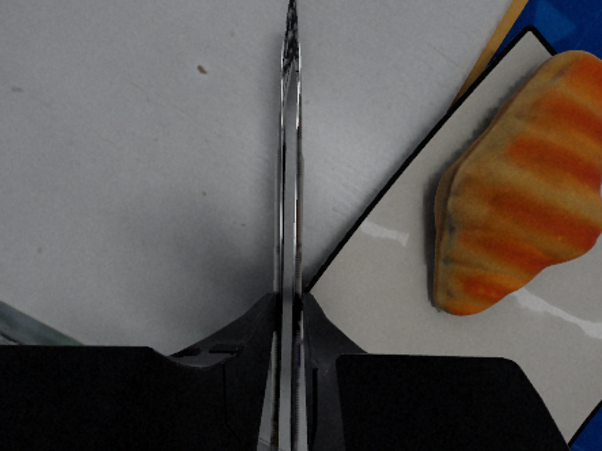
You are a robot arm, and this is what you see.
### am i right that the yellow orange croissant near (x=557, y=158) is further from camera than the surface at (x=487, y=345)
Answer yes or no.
No

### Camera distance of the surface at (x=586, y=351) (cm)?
19.7 centimetres

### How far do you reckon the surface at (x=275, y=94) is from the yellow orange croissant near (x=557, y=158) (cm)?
16.1 centimetres

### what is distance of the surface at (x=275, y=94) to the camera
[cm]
19.4 centimetres

